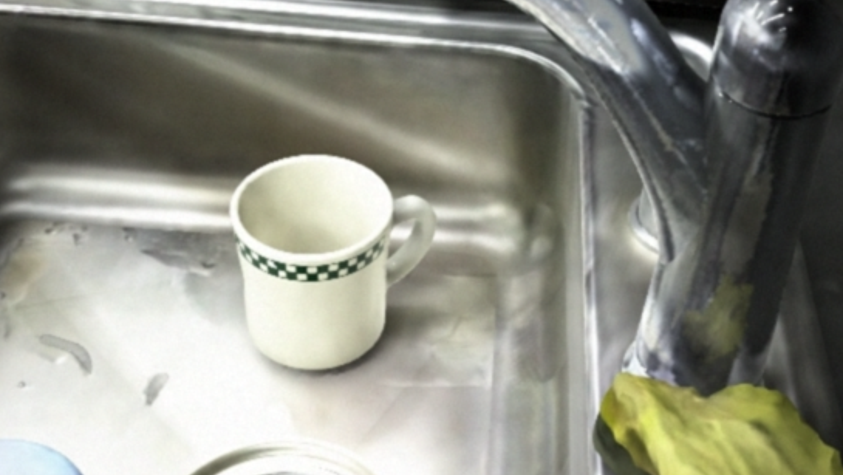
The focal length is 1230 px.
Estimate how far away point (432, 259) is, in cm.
71.6
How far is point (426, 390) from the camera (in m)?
0.646
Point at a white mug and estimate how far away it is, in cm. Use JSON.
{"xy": [294, 214], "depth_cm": 66.5}
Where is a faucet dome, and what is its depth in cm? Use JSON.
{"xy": [775, 23], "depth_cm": 36.8}
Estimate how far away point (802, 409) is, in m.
0.480
